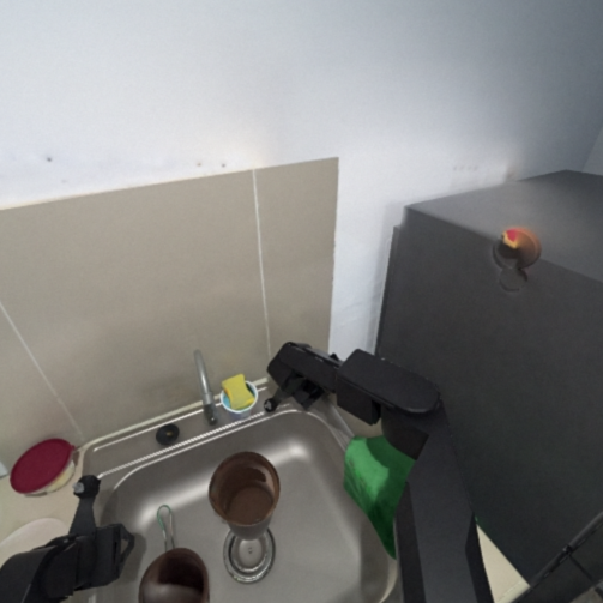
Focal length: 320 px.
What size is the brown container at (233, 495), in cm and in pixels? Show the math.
Physical size ≈ 16.4 cm
Opposite edges: (222, 461), (270, 520)
Apparent size = √((270 - 222)² + (520 - 461)²) = 76 px
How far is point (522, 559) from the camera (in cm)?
68.6
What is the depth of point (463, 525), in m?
0.378
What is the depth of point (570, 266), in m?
0.480
